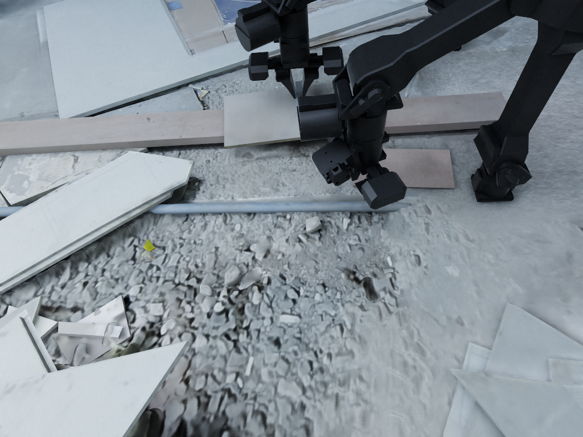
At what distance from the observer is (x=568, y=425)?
1.773 ft

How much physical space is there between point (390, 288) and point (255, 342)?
9.74 inches

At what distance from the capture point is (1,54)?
1166 millimetres

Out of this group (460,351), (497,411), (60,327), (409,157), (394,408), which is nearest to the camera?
(497,411)

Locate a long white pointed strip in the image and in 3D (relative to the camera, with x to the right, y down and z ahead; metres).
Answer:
(42, 231), at (-0.469, 0.025, 0.766)

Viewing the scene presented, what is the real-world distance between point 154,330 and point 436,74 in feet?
2.753

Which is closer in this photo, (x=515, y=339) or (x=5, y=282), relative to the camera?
(x=515, y=339)

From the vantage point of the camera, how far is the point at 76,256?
76.5cm

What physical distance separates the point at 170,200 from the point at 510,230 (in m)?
0.657

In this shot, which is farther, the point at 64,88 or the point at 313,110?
the point at 64,88

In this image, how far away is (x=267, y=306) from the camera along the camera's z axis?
0.701m

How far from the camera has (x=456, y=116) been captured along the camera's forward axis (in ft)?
2.791

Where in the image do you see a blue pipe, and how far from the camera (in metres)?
[337, 206], 0.783 metres

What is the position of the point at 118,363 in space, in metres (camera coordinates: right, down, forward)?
(-0.211, 0.177, 0.496)

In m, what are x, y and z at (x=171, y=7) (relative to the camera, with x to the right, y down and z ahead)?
(-0.361, -0.636, 1.224)

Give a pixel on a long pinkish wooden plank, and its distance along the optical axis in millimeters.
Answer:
(109, 135), 901 millimeters

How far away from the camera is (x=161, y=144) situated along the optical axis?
89.3 centimetres

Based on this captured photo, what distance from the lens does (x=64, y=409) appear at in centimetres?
47.0

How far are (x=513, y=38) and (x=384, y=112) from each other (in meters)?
0.717

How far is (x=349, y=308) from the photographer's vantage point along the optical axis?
2.261 ft
